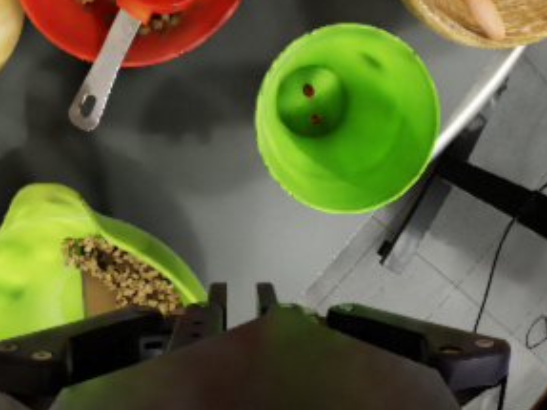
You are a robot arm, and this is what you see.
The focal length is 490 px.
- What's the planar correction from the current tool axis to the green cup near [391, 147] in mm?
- 80 mm to the right; 67 mm up
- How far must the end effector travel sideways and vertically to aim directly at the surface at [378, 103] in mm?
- 80 mm to the right; 93 mm up
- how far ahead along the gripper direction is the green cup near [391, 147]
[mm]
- 60 mm
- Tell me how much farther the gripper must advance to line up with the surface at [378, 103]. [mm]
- 83 mm
